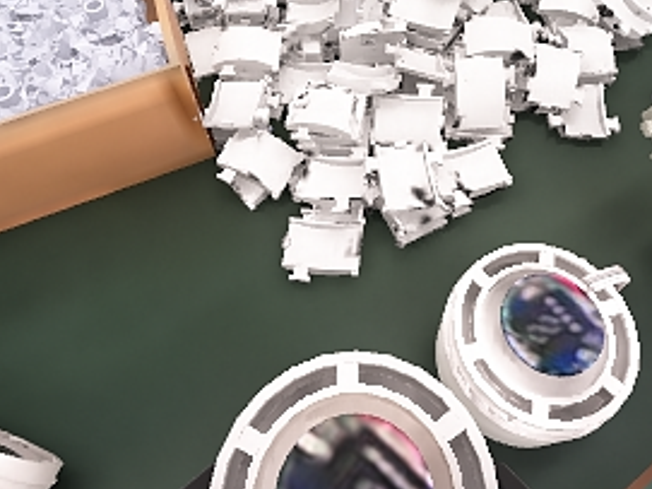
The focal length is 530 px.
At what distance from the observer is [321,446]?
0.10 m

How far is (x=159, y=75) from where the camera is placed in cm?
19.8

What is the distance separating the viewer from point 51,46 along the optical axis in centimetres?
21.6

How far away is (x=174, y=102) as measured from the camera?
210 mm

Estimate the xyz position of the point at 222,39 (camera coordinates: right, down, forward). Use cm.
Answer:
(-4.8, -9.7, 24.5)

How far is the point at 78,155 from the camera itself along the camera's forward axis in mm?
214

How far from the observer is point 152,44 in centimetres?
21.0

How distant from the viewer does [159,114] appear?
212 millimetres

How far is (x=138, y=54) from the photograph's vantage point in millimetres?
207

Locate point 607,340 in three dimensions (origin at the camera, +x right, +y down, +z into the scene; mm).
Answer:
(81, 27, 148)
